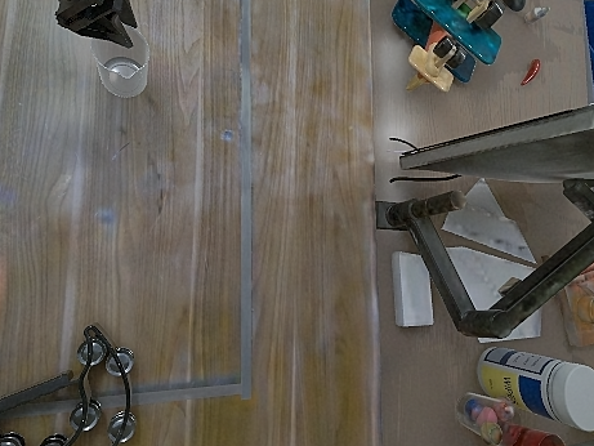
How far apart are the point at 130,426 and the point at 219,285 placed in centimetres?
23.2

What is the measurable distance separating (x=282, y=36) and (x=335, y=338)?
1.900ft

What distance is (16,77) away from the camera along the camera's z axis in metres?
0.639

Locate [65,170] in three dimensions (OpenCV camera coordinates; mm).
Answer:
(-348, -79, 643)

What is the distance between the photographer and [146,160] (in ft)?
2.242

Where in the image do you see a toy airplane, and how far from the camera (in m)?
[470, 31], 0.894 m

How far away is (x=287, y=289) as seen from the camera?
2.403 ft

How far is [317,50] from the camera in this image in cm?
81.6

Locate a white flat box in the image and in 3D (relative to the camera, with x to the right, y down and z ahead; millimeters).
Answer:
[415,298], at (242, 153, 825)

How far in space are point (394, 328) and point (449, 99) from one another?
21.63 inches

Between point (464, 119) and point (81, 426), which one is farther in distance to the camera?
point (464, 119)

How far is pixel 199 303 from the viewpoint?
0.681 meters

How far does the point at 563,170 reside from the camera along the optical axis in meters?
0.615

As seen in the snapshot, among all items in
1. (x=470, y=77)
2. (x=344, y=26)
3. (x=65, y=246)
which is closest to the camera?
(x=65, y=246)

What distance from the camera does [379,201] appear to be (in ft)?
2.801

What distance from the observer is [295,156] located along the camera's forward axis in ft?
2.529

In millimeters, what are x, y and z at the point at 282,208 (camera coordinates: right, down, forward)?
(-24, -27, 749)

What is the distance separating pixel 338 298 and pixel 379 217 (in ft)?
0.653

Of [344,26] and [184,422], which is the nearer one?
[184,422]
